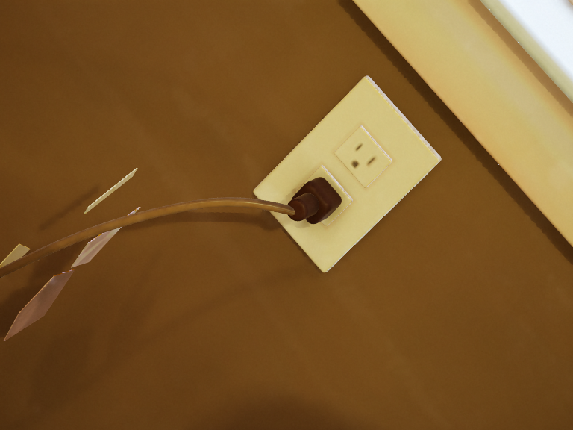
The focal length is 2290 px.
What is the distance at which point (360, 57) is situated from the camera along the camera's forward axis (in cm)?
149.0

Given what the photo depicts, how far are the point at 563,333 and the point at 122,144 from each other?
1.098ft

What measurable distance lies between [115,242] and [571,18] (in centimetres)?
36.1

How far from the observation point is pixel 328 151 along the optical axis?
1507 millimetres

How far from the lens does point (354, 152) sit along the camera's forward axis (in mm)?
1497

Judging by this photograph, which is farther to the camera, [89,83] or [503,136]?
[89,83]

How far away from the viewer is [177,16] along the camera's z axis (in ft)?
5.055

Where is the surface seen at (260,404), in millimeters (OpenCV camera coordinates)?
(-18, 130, 1575)

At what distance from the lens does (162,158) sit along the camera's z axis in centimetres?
156.8

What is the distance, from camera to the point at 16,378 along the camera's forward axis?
5.438ft

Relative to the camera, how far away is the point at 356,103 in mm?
1491

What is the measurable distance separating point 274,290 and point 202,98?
138mm

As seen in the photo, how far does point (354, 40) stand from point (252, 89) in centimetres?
8.2

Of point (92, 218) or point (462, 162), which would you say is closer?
point (462, 162)

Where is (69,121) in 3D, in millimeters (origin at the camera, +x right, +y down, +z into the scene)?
(-151, -65, 1594)

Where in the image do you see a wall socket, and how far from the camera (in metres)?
(383,148), 1.489 metres

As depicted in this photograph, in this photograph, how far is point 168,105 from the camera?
1558mm
